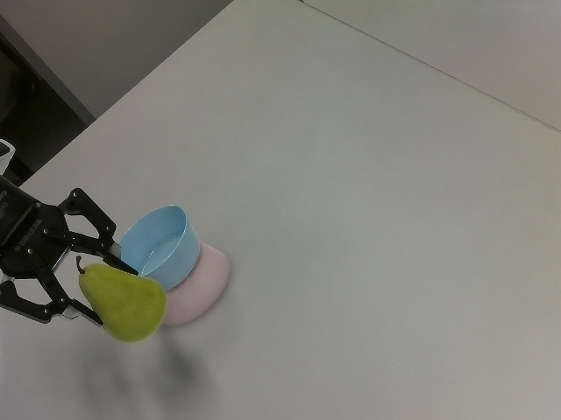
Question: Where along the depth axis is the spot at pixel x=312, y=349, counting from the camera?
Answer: 0.92 m

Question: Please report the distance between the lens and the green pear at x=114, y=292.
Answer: 0.83 m

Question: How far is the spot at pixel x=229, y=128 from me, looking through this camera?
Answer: 1.34 m

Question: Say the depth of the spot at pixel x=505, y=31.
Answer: 1.11 m

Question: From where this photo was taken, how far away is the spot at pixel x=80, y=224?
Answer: 1.41 m

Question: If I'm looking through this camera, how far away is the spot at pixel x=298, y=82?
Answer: 1.32 m

